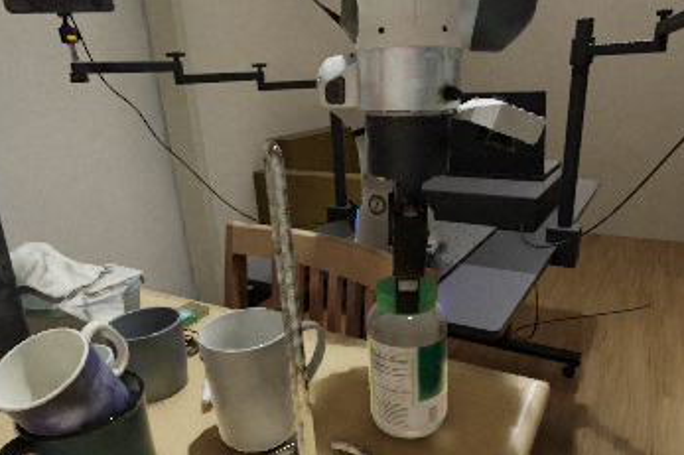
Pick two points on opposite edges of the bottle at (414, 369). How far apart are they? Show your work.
True span ~ 7.7 cm
Edges: (368, 369), (446, 369)
Apparent span = 446 - 368 = 78 px
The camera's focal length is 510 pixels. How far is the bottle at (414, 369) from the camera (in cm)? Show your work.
Depth = focal length * true span / apparent span = 510 * 7.7 / 78 = 50.3 cm
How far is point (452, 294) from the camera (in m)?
0.925
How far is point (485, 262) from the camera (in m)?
1.065
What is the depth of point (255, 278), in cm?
104.5
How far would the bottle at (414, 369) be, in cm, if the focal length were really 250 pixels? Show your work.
Depth = focal length * true span / apparent span = 250 * 7.7 / 78 = 24.7 cm
